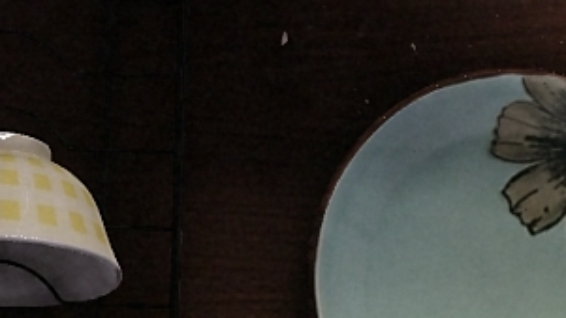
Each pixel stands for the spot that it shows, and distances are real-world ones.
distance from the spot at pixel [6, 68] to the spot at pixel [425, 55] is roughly twenty centimetres
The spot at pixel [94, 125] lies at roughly one hundred ten centimetres from the camera.
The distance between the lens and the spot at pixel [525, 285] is one hundred ten centimetres.
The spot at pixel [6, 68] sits one hundred ten centimetres from the camera.
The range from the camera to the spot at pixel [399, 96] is one hundred twelve centimetres.
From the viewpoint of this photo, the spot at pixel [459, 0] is one hundred thirteen centimetres away.
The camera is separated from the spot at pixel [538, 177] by one hundred eleven centimetres.
